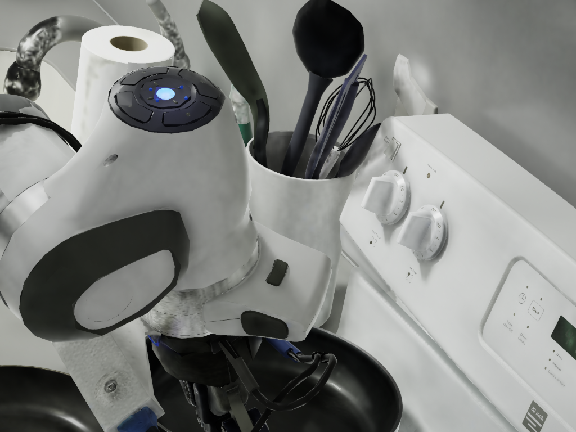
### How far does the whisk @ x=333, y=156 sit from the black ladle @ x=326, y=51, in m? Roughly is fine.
approx. 0.1 m

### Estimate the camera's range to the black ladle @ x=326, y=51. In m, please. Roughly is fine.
approx. 2.2 m

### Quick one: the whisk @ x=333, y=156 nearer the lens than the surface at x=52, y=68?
yep

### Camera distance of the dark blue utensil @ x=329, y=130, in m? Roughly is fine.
approx. 2.1 m

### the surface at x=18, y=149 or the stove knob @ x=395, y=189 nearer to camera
the surface at x=18, y=149

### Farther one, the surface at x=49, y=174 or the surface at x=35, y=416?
the surface at x=35, y=416

